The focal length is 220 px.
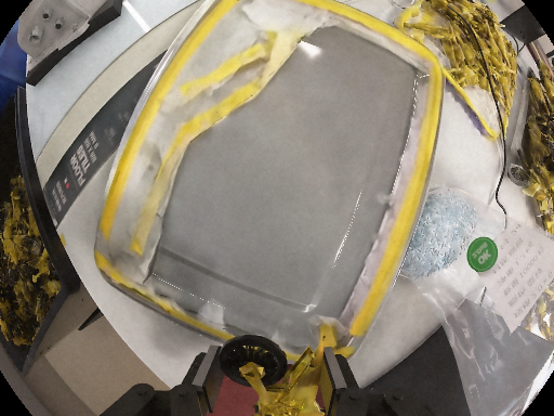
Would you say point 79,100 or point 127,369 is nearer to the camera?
point 79,100

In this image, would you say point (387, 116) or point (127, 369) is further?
point (127, 369)

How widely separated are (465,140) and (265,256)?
255 millimetres

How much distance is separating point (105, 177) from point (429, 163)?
307mm

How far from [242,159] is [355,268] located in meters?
0.132

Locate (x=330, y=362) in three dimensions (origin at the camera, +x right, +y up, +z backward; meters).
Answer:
(0.027, -0.078, -0.091)

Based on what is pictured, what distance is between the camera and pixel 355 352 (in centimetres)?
16.3

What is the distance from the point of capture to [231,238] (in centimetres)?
17.6

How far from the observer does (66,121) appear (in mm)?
172

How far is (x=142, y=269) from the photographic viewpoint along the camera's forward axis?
0.560ft

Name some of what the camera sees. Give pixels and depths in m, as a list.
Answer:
- yellow toy motorcycle (305,380): 0.092 m

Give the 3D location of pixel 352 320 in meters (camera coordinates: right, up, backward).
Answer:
(0.066, -0.099, -0.170)

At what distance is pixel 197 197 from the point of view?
0.175 meters

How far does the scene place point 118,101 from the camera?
0.173 metres

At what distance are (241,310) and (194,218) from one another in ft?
0.296

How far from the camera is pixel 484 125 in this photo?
0.166m

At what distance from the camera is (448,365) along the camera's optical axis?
13.2cm
